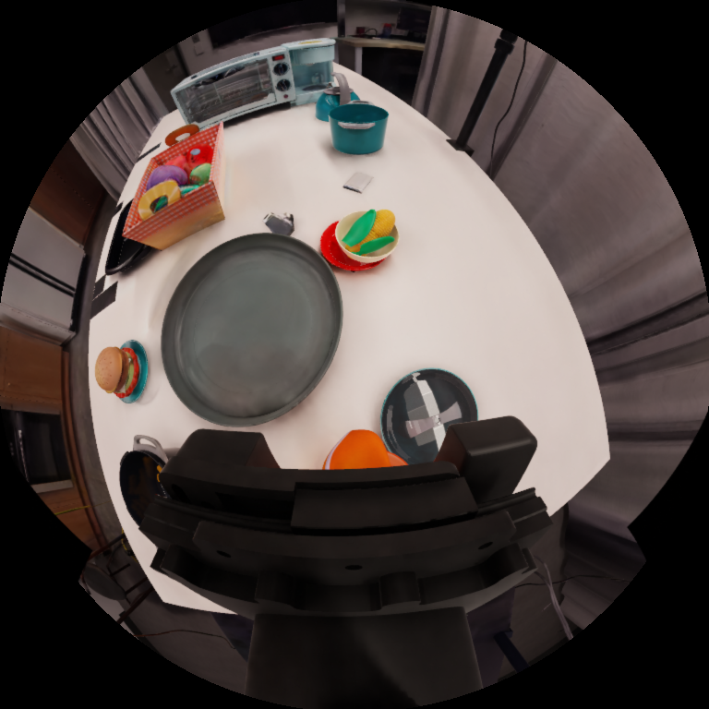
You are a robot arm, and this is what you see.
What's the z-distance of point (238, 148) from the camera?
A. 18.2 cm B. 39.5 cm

B

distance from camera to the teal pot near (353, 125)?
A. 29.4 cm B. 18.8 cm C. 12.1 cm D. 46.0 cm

A

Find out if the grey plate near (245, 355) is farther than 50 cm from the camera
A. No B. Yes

A

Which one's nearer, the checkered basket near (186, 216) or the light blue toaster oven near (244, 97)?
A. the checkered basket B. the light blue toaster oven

A

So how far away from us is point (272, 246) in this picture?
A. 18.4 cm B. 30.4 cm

B

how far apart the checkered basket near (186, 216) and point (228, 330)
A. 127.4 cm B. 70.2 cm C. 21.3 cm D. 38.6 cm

C

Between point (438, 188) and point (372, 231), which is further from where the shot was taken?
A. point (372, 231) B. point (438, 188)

B

